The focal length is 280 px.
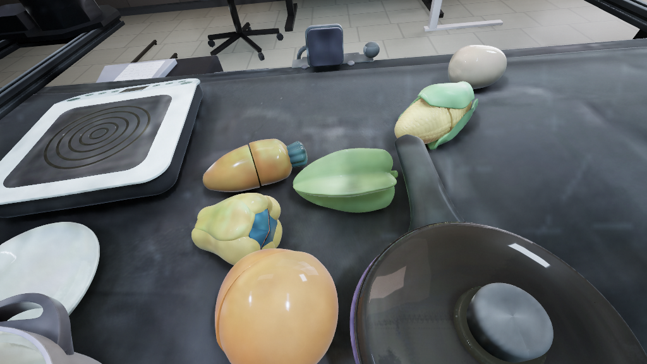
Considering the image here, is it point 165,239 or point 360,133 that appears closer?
point 165,239

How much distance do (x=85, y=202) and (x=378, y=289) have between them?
234mm

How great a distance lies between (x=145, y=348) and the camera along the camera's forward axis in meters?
0.16

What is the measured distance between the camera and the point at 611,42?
354 millimetres

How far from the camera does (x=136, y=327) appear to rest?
0.17 metres

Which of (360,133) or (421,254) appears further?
(360,133)

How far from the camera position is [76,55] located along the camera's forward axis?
0.46m

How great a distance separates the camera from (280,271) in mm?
123

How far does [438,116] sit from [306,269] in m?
0.17

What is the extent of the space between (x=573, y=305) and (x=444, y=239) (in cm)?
5.6

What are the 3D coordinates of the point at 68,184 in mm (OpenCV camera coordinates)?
(-196, 2, 213)

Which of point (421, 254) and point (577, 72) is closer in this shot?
point (421, 254)

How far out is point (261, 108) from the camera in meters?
0.32

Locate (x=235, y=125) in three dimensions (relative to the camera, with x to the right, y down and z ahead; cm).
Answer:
(-9.6, -6.1, 30.1)

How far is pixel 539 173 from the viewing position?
0.731ft

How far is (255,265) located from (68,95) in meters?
0.44

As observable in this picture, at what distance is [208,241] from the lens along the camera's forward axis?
171 mm

